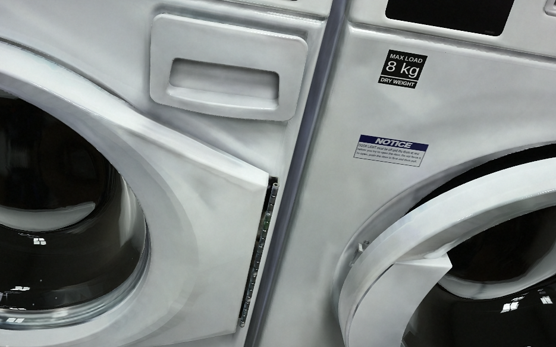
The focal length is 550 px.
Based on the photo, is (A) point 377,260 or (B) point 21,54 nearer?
(B) point 21,54

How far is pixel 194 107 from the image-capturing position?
521mm

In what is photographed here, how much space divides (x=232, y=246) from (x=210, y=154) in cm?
12.1

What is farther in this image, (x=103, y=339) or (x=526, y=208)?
(x=103, y=339)

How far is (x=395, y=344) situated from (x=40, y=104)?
19.02 inches

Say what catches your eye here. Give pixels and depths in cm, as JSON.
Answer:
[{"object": "detergent drawer", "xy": [224, 81], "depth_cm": 51.4}]

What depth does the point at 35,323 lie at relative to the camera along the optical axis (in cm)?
75.2

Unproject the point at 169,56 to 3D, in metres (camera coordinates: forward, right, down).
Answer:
(0.488, -0.097, -0.105)

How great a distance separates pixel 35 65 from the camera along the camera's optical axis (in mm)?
499

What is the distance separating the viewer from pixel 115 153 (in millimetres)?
534

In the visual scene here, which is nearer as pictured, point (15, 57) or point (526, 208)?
point (15, 57)

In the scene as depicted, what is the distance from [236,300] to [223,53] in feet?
1.079

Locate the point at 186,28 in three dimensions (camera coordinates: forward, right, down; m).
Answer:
(0.471, -0.079, -0.125)

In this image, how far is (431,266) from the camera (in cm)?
58.6

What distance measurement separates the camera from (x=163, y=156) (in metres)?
0.532

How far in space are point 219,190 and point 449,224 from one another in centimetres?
23.4

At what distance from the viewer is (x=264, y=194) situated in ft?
1.881

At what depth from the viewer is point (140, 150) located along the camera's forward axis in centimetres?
52.7
